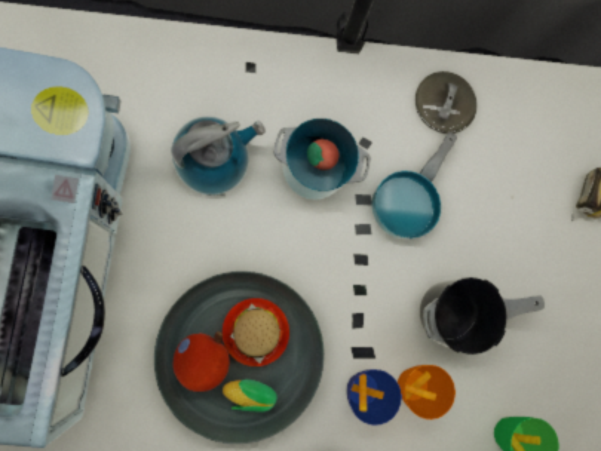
(1) How far back from the toy hamburger at <248, 338> is the teal pot at <318, 187> along the optical axis? Roughly is fine. Don't use digits.
Solution: twelve centimetres
(2) Check whether the distance from the camera to the black pot at <463, 324> is below 220 centimetres.
Solution: yep
(3) Who's farther from the camera here, the teal frying pan at <396, 209> or the light blue toaster at <0, 290>?
Solution: the teal frying pan
(4) From the camera's viewpoint, is point <208, 416> closer in than point <25, 195>?
Solution: nope
